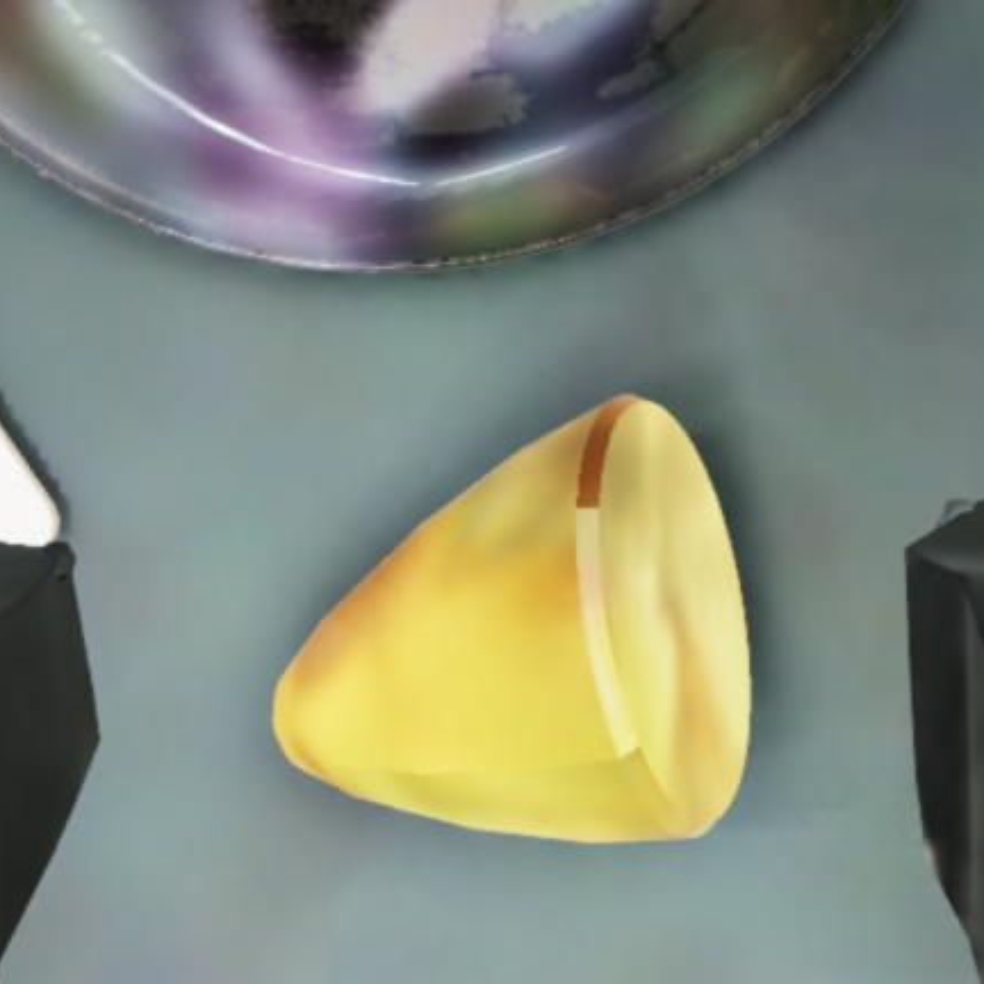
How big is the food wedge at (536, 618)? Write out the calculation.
True size ≈ 3.8 cm
Endpoints: (324, 618), (744, 618)
Size in the image = 744 - 324 = 420 px
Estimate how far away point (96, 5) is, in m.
0.186
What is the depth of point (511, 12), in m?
0.184
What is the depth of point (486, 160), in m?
0.186
